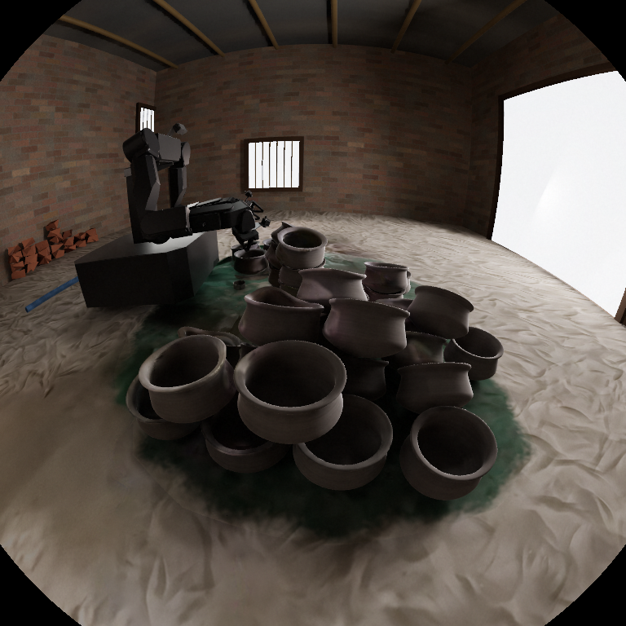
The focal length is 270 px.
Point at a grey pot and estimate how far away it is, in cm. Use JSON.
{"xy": [288, 384], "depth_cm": 50.6}
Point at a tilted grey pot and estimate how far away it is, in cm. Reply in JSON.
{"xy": [191, 361], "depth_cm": 53.4}
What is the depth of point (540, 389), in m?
0.616
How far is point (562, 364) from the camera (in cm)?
70.6
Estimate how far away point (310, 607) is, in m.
0.221
